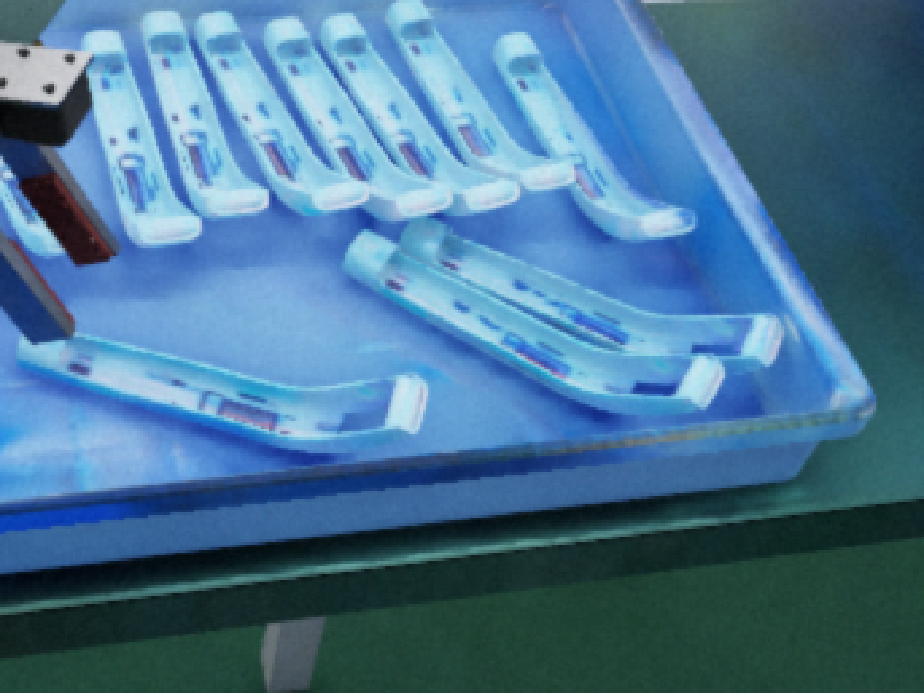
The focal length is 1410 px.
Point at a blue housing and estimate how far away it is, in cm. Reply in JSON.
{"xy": [160, 381], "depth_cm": 56.9}
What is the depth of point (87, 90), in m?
0.444
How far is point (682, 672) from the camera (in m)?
1.382
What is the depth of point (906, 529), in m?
0.584
